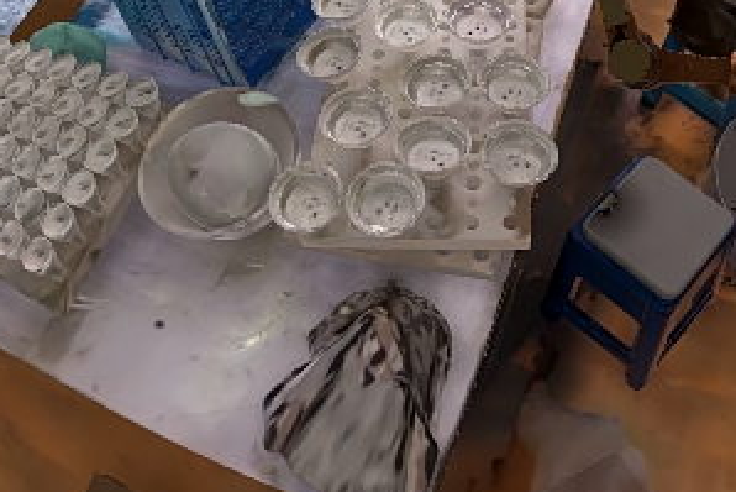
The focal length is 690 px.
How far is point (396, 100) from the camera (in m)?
1.215
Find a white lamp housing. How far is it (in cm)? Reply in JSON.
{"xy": [497, 18], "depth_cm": 122.4}
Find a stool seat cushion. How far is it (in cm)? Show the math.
Position in the image: (640, 226)
Endpoints: (613, 190), (706, 263)
Span in pixels = sqrt((706 - 613)^2 + (263 - 190)^2) = 118 px
Actual span ≈ 25.4 cm
Distance = focal length * actual span / span in pixels = 690 * 25.4 / 118 = 148.5 cm
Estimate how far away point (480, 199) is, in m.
1.100
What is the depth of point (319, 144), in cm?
117.9
